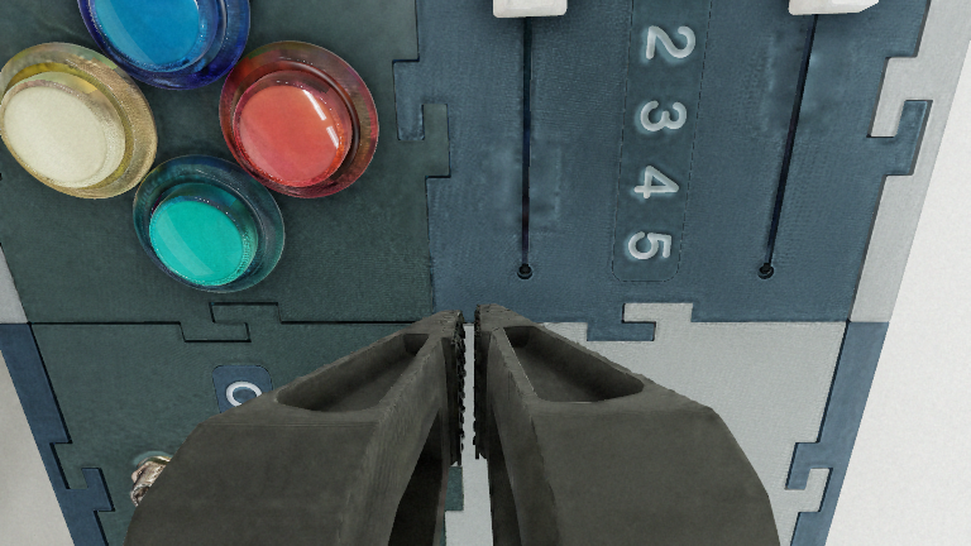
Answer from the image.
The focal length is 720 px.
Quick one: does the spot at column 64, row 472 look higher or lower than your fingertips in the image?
Lower.
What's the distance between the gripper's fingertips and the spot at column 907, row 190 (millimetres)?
102 millimetres.
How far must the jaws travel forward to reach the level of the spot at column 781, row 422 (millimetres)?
32 millimetres.
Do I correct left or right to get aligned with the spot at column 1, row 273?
Left.
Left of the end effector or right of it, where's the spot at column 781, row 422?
Right.
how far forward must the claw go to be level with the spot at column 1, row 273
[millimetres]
34 millimetres.
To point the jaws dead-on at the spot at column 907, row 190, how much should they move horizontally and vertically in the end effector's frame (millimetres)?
Right: 95 millimetres, then up: 20 millimetres.
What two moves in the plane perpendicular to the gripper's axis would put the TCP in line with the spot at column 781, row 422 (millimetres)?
Right: 80 millimetres, then down: 45 millimetres.
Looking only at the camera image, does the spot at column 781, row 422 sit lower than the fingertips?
Yes.
